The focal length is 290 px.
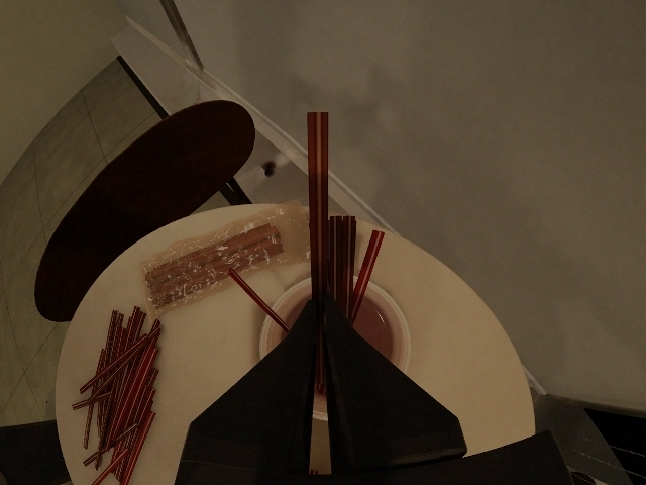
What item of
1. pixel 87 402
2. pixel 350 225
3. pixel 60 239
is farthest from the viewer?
pixel 60 239

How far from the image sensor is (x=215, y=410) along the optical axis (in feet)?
0.15

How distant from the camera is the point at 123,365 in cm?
19.7

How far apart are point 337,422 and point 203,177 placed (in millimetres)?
514

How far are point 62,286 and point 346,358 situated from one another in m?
0.56

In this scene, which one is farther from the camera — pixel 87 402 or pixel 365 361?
pixel 87 402

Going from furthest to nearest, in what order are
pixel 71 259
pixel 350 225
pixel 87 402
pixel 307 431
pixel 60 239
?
pixel 71 259
pixel 60 239
pixel 87 402
pixel 350 225
pixel 307 431

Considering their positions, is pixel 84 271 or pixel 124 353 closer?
pixel 124 353

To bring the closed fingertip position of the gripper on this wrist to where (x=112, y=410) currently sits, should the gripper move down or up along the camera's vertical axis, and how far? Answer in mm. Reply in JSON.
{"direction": "down", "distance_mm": 129}

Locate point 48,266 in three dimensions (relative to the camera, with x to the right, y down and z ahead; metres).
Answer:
(-0.470, 0.041, 0.336)

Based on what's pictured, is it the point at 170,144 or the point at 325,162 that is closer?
the point at 325,162

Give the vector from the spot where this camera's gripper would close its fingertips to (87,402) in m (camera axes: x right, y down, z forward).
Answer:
(-0.231, 0.131, 0.072)

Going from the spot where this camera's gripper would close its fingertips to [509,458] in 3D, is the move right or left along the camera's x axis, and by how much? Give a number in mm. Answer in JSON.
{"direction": "right", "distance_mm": 33}

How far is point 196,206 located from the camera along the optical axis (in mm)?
550

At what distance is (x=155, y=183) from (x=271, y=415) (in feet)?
1.73

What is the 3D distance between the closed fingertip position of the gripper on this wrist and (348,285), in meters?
0.04

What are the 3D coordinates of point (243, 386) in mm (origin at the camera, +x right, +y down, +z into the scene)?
(-17, 30, 54)

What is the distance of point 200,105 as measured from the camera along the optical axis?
1.261ft

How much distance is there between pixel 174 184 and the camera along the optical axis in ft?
1.59

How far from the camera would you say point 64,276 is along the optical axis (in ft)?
1.21

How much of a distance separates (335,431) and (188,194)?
0.54 meters

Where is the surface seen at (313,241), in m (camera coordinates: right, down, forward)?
(-0.003, 0.000, 0.097)

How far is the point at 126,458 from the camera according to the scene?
17.2 cm

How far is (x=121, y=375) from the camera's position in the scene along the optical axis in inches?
7.72

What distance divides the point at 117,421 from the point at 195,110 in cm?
42.4

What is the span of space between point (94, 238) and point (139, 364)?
1.151 feet

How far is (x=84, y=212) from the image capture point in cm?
37.8
